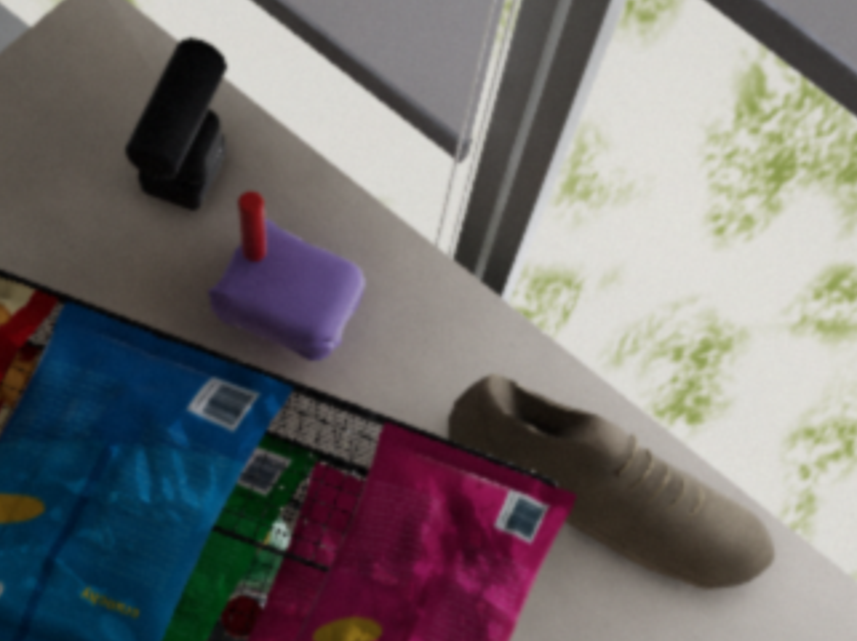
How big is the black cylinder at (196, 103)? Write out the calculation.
Real size ~ 15.7 cm
Edges: (153, 197), (221, 52)
Size in the image = sqrt((221 - 153)**2 + (197 - 52)**2) = 160 px
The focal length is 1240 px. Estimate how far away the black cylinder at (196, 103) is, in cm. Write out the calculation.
Depth = focal length * real size / size in the image = 1240 * 15.7 / 160 = 121.7 cm
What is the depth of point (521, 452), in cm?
110.4
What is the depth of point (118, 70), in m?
1.25
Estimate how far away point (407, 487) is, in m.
0.77
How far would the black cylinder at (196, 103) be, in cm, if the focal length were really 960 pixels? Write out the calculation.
Depth = focal length * real size / size in the image = 960 * 15.7 / 160 = 94.2 cm
